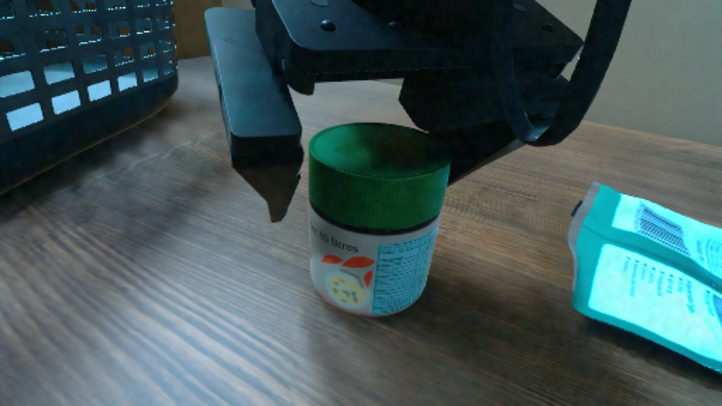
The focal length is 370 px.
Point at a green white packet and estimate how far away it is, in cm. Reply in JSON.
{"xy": [621, 285], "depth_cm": 20.1}
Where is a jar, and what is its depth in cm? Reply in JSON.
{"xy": [349, 257], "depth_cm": 17.0}
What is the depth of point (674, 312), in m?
0.188
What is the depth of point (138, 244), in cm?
23.3
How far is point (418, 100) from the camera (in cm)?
12.2
